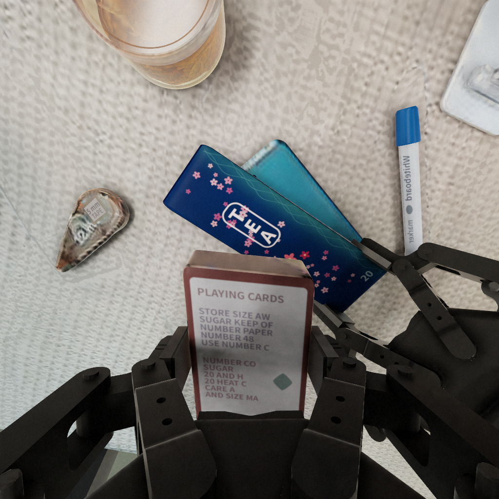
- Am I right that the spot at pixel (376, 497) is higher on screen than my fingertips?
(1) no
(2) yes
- (1) no
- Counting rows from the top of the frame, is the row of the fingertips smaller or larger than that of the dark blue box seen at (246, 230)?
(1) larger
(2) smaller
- (1) larger
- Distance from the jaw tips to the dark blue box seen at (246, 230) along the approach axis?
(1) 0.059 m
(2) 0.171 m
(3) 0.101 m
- (1) 0.059 m
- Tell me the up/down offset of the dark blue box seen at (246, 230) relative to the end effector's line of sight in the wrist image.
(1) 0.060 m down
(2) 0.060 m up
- (2) 0.060 m up
